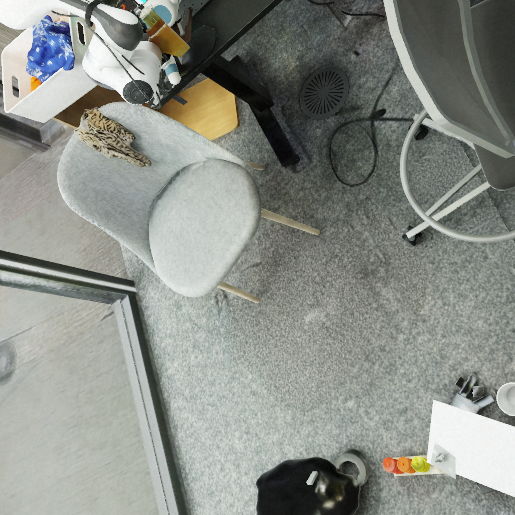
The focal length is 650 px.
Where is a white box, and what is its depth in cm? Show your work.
Position in the image: (472, 446)
Opposite edges: (475, 480), (495, 420)
Size in pixels = √((495 − 475)² + (480 − 420)²) = 63 px
Physical size ≈ 18.3 cm
Distance = focal length × physical size / size in pixels = 650 × 18.3 / 63 = 188.8 cm
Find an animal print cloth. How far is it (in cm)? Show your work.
Position in the image: (113, 142)
Opposite edges: (81, 117), (147, 166)
Size in pixels = √((147 − 81)² + (166 − 117)²) = 82 px
Physical size ≈ 26.4 cm
Distance = focal length × physical size / size in pixels = 650 × 26.4 / 82 = 209.3 cm
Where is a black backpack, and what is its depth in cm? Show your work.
Position in the image: (316, 495)
Opposite edges: (256, 506), (359, 506)
Size in pixels = 359 − 256 = 103 px
Physical size ≈ 33.8 cm
Distance = focal length × physical size / size in pixels = 650 × 33.8 / 103 = 213.3 cm
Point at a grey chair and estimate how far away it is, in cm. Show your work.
Position in the image: (203, 207)
Opposite edges: (138, 256), (224, 149)
Size in pixels = √((224 − 138)² + (256 − 149)²) = 137 px
Physical size ≈ 48.2 cm
Distance = focal length × physical size / size in pixels = 650 × 48.2 / 137 = 228.7 cm
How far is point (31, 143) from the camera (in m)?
3.420
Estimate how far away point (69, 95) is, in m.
2.334
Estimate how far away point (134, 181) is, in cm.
223.1
